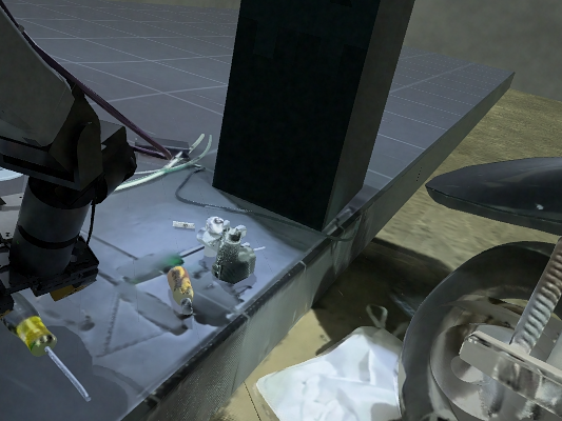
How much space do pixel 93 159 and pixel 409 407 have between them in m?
0.551

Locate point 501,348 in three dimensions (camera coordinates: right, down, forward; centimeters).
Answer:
(24.8, 15.6, 58.4)

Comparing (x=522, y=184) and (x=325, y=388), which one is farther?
(x=325, y=388)

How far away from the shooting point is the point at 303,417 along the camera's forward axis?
722mm

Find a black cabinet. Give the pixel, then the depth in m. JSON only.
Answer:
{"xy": [311, 137], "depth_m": 0.928}

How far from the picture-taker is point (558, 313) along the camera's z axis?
631 mm

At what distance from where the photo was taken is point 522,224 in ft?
2.248

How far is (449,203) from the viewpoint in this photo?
77.1 centimetres

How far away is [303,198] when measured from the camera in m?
0.973

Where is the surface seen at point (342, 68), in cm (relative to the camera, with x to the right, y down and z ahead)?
(10.2, -23.7, 86.5)

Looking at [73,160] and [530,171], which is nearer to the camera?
[73,160]

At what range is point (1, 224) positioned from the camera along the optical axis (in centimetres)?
52.6

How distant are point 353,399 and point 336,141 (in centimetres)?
42.5

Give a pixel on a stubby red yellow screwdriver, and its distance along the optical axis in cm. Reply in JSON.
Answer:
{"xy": [181, 288], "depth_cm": 68.2}

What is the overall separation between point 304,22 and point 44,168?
1.851 ft

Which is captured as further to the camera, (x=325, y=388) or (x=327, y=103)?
(x=327, y=103)

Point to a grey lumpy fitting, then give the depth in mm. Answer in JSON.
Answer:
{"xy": [230, 262], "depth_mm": 761}

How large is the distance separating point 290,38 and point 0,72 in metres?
0.628

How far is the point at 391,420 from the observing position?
73.5cm

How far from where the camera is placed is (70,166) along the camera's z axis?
42.8 cm
